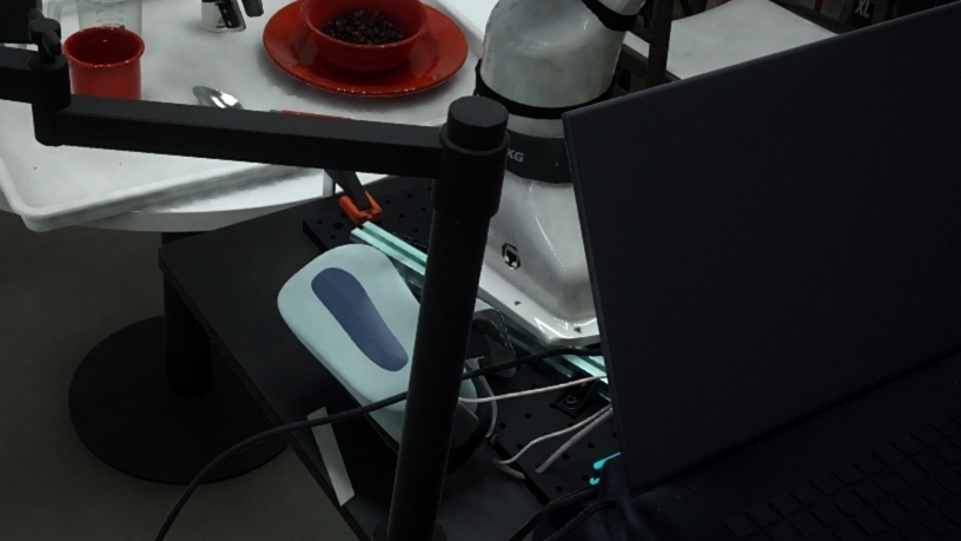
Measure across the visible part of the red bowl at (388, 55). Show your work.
Actual size ≈ 15.2 cm
Edge pixels: (306, 27), (429, 27)
Size in pixels = 429 − 306 = 123 px
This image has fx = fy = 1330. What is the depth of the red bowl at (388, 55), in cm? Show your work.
Distance = focal length × actual size ÷ size in pixels = 1330 × 15.2 ÷ 123 = 164.4 cm
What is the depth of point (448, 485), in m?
1.039
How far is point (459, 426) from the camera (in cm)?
97.5
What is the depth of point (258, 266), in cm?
123.6
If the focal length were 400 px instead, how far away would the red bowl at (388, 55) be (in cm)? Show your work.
Distance = focal length × actual size ÷ size in pixels = 400 × 15.2 ÷ 123 = 49.4 cm
